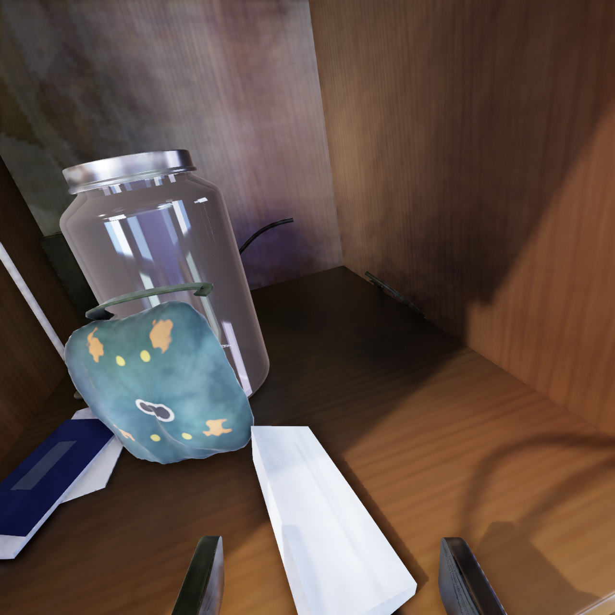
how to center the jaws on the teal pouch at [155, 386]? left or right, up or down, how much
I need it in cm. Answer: left 8.0 cm / up 3.7 cm
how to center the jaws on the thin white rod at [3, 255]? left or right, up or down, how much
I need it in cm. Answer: left 22.2 cm / up 10.0 cm
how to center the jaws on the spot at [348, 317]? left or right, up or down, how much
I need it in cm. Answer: right 3.4 cm / up 3.9 cm
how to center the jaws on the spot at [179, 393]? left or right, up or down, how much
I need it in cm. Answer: left 6.9 cm / up 3.4 cm
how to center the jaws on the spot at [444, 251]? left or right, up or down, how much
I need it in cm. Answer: right 9.5 cm / up 10.3 cm
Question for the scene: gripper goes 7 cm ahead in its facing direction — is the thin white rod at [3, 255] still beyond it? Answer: yes
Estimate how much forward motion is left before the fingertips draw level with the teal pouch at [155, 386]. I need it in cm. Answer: 4.7 cm
